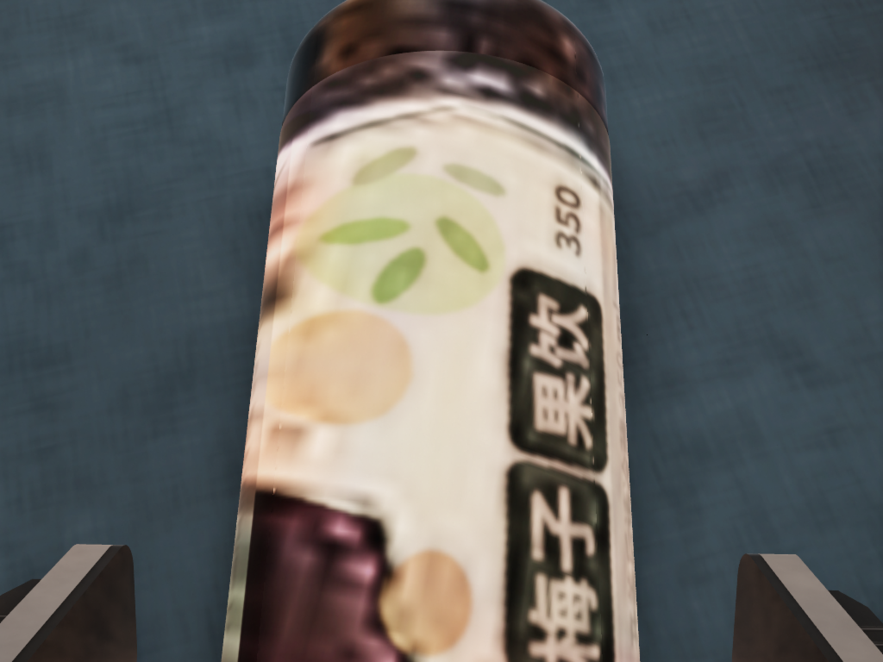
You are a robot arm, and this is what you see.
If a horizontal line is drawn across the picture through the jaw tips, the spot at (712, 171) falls above it.
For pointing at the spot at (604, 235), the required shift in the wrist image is up.
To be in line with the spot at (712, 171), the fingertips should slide 7 centimeters to the right.
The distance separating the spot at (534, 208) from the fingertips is 6 centimeters.
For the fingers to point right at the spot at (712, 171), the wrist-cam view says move up.
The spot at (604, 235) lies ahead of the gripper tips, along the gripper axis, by 4 centimeters.
